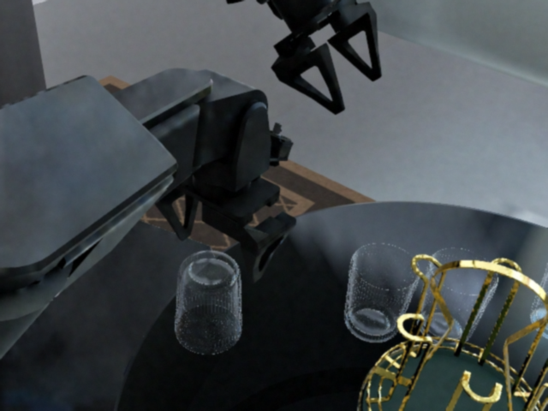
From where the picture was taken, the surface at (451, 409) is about 0.560 meters away.
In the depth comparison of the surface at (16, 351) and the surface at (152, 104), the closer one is the surface at (152, 104).
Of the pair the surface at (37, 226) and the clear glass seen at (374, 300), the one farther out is the clear glass seen at (374, 300).
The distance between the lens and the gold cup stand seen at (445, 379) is 0.715 meters.
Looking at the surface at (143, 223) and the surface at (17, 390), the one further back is the surface at (143, 223).
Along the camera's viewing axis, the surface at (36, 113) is 0.332 meters out.
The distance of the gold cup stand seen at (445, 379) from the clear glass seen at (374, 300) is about 0.124 meters.
